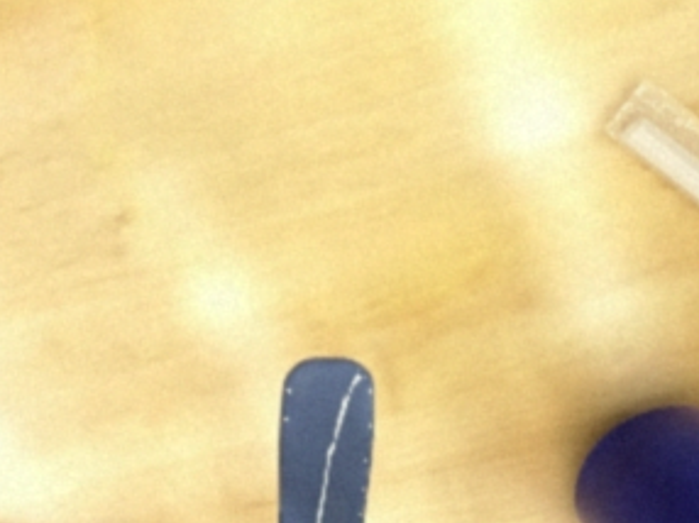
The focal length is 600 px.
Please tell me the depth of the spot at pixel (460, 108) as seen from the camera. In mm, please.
About 202mm.
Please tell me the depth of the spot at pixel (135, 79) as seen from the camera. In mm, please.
About 188mm.
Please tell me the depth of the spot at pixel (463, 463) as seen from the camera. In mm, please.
About 220mm.
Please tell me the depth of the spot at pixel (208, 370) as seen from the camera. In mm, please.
About 204mm.
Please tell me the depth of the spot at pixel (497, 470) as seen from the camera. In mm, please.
About 222mm.
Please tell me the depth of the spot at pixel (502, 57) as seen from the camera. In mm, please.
About 202mm.
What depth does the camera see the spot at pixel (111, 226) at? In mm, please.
About 193mm.
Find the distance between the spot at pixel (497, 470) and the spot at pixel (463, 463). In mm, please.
About 13mm.
